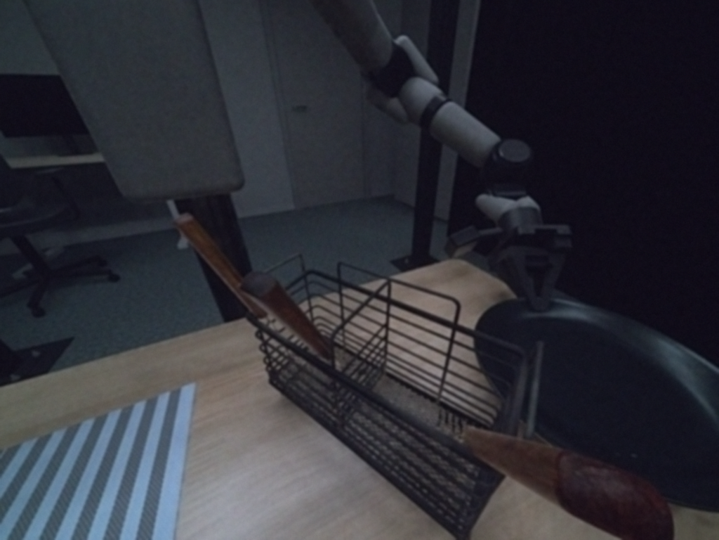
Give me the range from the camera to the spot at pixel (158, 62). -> 30.7 cm
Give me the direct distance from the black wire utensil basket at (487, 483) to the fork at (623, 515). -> 9.5 cm
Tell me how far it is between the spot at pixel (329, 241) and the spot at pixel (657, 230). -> 179.4 cm
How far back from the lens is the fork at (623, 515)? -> 4.1 cm
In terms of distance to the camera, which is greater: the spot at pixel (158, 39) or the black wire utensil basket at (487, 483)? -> the spot at pixel (158, 39)
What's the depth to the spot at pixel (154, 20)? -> 29.1 cm
